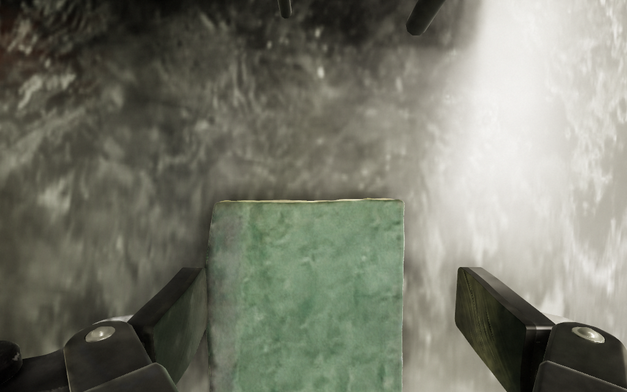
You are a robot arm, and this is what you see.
measured distance the point at x=78, y=154 to the black rod at x=423, y=10	14.5 cm
the black rod at x=423, y=10 camera range	11.2 cm
the point at x=342, y=16 to the point at x=247, y=81 straight line	4.9 cm
larger camera distance the point at x=247, y=81 or the point at x=256, y=288	the point at x=247, y=81
depth at the point at x=155, y=55	13.8 cm
sensor-to-point at x=78, y=154 distance	13.6 cm
